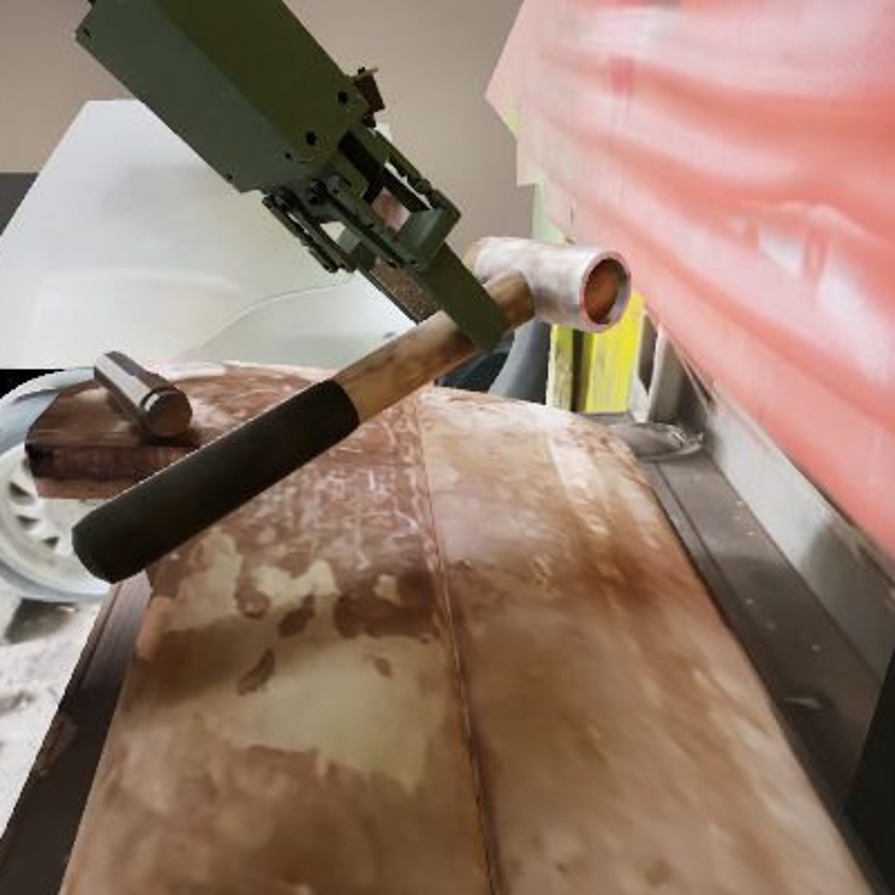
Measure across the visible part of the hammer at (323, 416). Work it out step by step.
True span ≈ 21.1 cm
Edge pixels: (80, 562), (463, 333)
Span in pixels = sqrt((463 - 80)^2 + (562 - 333)^2) = 446 px
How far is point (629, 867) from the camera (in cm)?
29.2
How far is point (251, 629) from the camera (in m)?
0.36
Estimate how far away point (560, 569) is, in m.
0.45
